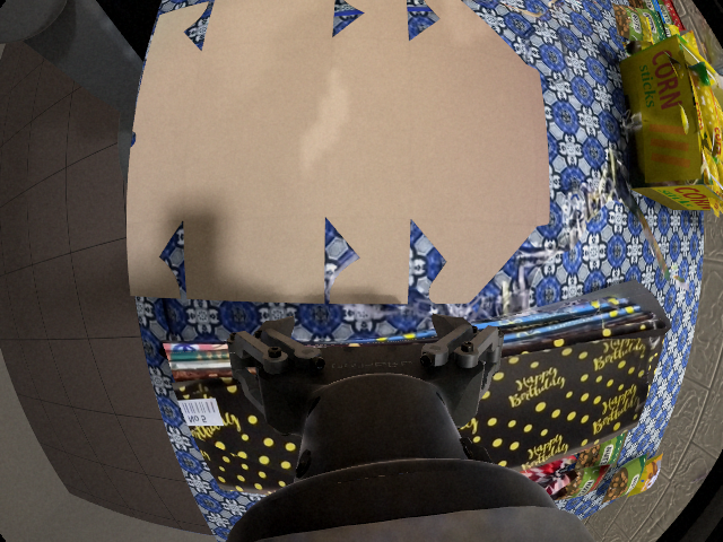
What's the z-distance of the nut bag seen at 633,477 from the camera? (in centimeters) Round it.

roughly 29 cm

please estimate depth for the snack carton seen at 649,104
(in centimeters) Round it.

roughly 21 cm

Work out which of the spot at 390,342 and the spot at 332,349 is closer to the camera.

the spot at 332,349

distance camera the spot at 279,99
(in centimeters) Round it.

roughly 24 cm

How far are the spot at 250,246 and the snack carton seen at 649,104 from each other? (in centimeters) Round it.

roughly 46 cm

